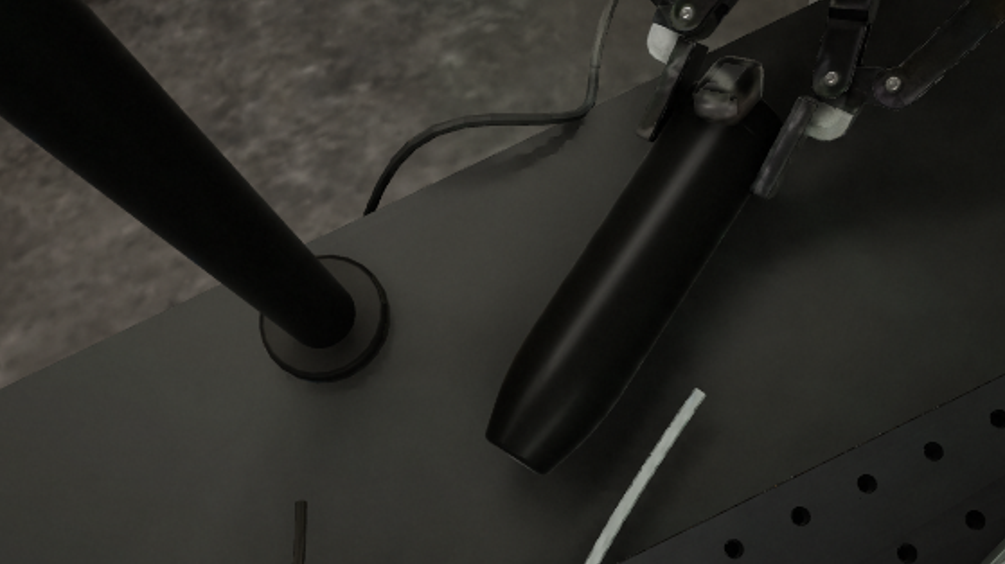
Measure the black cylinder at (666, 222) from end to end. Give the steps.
Actual size: about 15.0 cm
Edges: (513, 457), (762, 76)
Size in pixels = sqrt((762 - 513)^2 + (457 - 76)^2) = 455 px
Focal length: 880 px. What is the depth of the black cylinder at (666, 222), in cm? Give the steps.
Depth = focal length * actual size / size in pixels = 880 * 15.0 / 455 = 29.0 cm
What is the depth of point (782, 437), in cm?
32.2
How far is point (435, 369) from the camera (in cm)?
34.3
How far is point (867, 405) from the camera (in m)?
0.322
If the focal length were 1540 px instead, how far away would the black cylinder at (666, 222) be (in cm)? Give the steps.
Depth = focal length * actual size / size in pixels = 1540 * 15.0 / 455 = 50.8 cm
